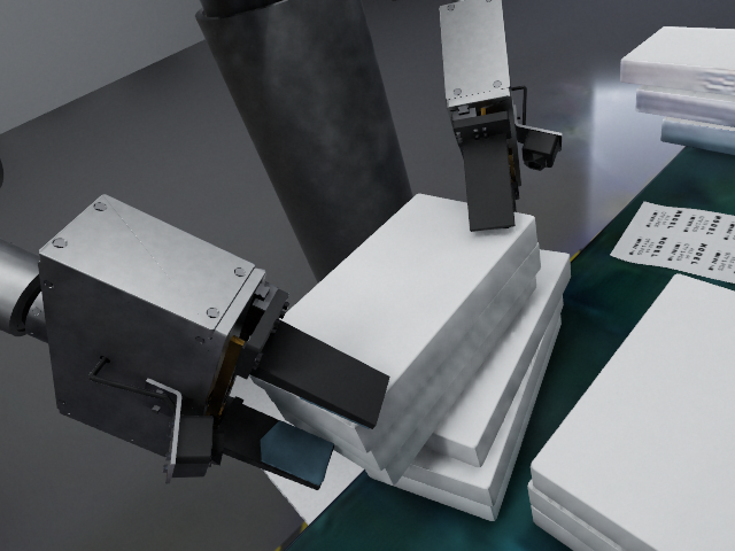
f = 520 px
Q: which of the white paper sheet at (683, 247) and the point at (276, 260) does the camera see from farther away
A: The point at (276, 260)
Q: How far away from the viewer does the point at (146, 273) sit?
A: About 229 mm
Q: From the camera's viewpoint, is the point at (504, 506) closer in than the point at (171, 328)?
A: No
